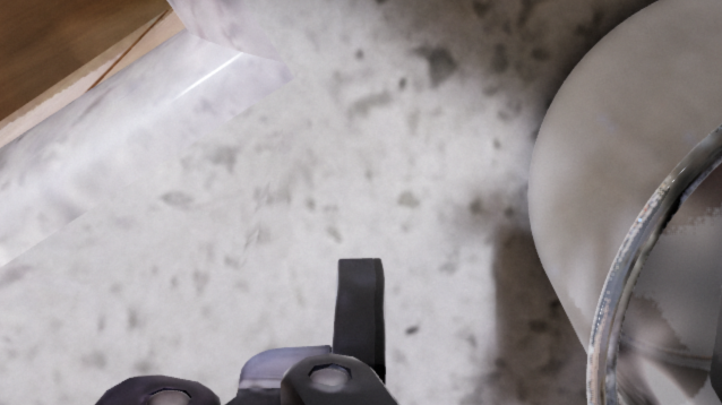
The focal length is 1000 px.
[request] how far should the hand go to the side and up or down to be in front of the surface at (396, 339)
[reply] left by 0.8 inches, down by 1.4 inches
[request] How much more must the gripper move forward for its fingers to be level with the surface at (518, 325)?
[reply] 2.4 inches
[request] Please report the left/right offset of the surface at (317, 101) from the gripper.
[reply] left by 1.5 inches
